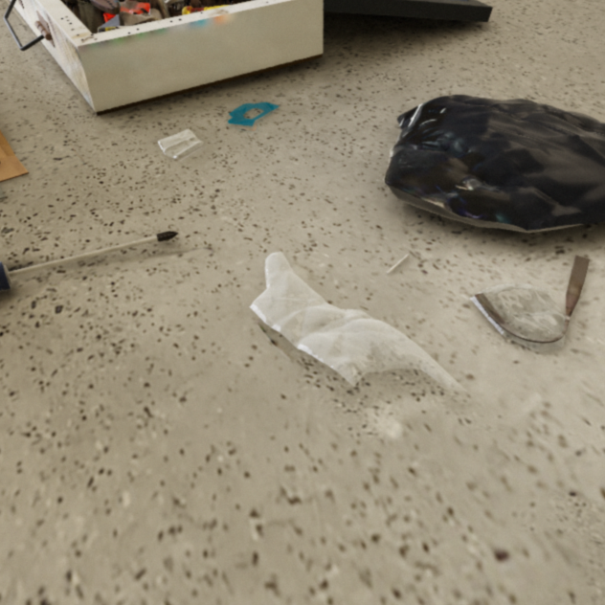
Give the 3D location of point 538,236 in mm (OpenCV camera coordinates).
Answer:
(220, -61, 563)

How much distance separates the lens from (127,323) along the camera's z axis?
0.479m

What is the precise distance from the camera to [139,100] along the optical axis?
0.743 m

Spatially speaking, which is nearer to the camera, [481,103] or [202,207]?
[202,207]

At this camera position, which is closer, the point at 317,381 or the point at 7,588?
the point at 7,588

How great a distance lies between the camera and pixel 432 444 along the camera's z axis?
39.7cm

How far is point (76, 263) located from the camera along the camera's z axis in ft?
1.743

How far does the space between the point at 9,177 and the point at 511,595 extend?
1.918 ft

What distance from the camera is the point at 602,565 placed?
1.110 ft

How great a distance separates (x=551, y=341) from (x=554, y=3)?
0.839m

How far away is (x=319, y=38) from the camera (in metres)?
0.819

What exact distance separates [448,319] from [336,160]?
0.841 feet

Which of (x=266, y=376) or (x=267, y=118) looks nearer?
(x=266, y=376)

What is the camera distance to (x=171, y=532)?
35.3cm

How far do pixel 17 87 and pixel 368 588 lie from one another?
0.738 metres

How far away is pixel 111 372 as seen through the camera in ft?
1.449

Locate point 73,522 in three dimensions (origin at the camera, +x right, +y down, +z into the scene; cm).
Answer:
(-13.5, 12.9, 35.8)

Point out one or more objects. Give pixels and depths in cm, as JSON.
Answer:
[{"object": "white tool box", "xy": [114, 72], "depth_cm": 70.8}, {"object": "black bin bag", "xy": [578, 162], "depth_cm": 57.1}, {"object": "white translucent scrap", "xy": [293, 315], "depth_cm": 46.3}, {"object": "brown strap", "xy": [572, 291], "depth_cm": 50.4}, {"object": "small clear plastic bag", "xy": [175, 145], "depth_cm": 67.1}]
